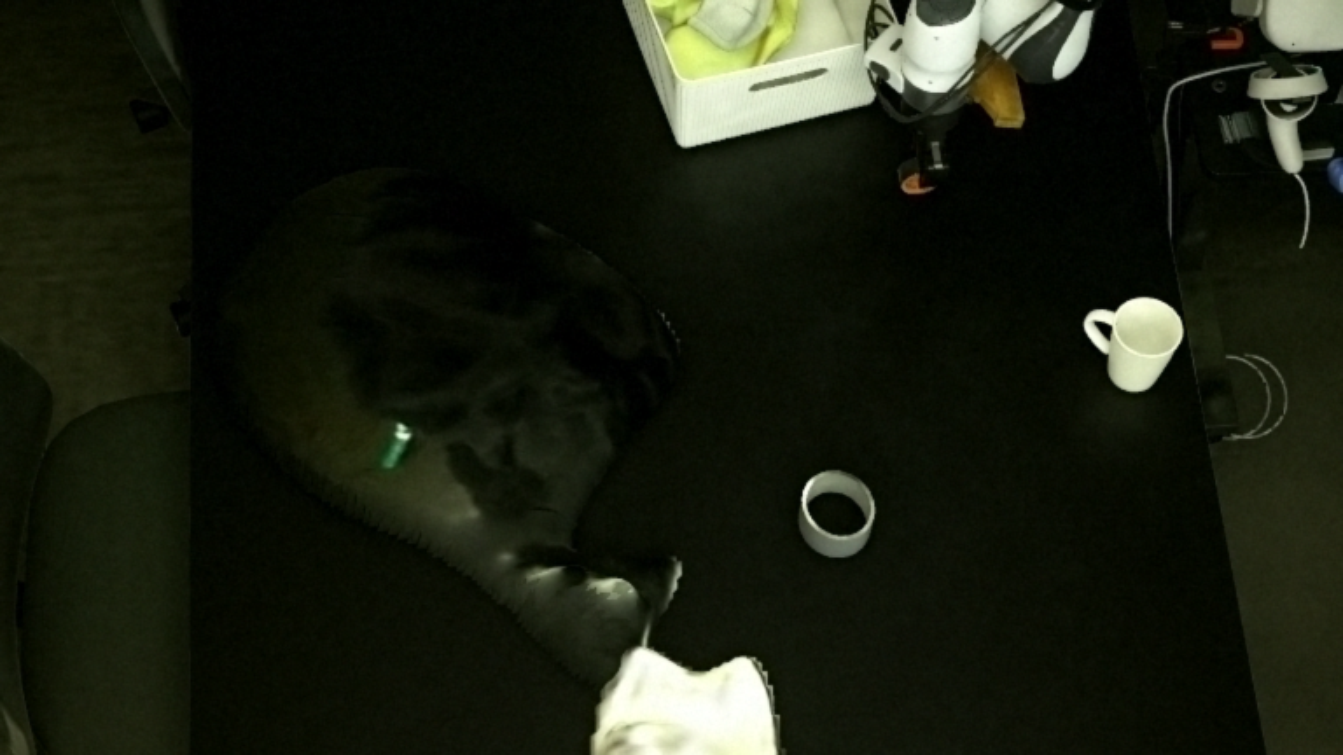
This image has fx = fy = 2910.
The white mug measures 0.1 meters across.
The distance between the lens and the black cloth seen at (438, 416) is 3.4 meters.
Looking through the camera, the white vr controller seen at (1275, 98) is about 3.5 meters away.
